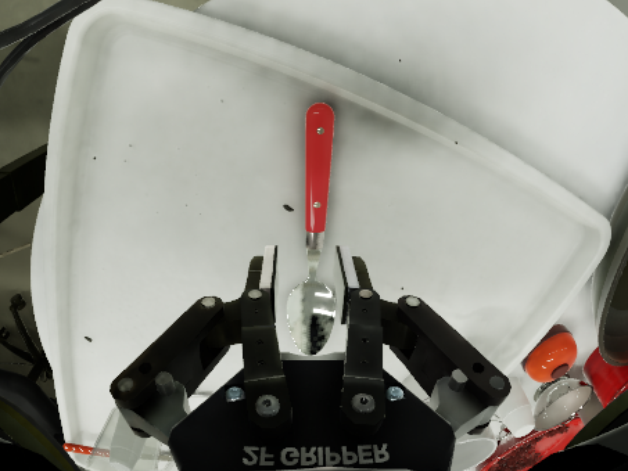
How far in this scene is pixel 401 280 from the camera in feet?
0.94

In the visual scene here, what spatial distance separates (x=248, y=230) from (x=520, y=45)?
23.7cm

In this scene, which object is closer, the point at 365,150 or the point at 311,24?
the point at 311,24

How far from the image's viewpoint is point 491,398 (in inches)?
3.94

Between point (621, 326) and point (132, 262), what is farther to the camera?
point (621, 326)

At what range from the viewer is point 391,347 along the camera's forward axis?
150 mm

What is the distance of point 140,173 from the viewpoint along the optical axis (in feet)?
0.76

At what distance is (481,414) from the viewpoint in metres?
0.10

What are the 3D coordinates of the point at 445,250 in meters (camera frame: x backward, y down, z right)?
(-0.275, 0.012, 0.103)

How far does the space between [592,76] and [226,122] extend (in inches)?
11.15

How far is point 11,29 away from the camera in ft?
0.24

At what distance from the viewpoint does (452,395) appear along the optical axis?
4.26 inches

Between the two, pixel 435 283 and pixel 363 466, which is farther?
pixel 435 283

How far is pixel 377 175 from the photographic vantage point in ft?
0.79

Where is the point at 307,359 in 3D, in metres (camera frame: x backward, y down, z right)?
(-0.118, 0.042, -0.002)

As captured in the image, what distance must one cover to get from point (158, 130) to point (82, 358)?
0.27m

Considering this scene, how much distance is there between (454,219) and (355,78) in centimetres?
13.4
